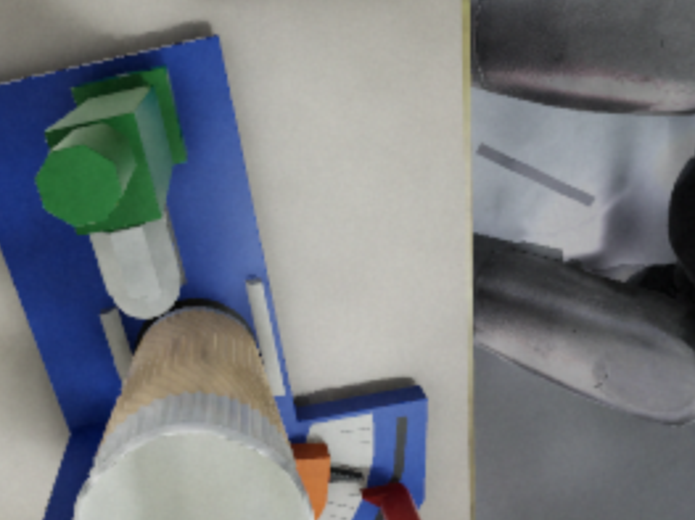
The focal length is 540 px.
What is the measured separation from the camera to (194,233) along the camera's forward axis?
0.21 metres

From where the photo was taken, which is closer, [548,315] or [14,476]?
[14,476]

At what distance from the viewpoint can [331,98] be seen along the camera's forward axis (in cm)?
21.6

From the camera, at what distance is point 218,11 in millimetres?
189

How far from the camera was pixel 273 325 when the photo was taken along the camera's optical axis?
240 millimetres

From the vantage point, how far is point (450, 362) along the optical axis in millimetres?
286

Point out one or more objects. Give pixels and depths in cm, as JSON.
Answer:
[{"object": "white rounded cylinder", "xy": [151, 260], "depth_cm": 14.3}]

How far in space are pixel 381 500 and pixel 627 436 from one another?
4.537ft

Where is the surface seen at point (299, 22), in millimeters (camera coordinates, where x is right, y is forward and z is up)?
(-21, 199, 91)

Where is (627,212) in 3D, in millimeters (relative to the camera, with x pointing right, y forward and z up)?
(511, 1243, 108)

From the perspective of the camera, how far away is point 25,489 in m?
0.26

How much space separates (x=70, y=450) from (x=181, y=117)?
0.509ft

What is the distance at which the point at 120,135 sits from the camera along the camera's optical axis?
123 millimetres

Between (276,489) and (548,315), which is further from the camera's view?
(548,315)

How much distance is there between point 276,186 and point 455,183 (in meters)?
0.08

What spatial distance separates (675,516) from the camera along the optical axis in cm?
166.4

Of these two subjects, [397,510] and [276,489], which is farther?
[397,510]

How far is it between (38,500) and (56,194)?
236mm
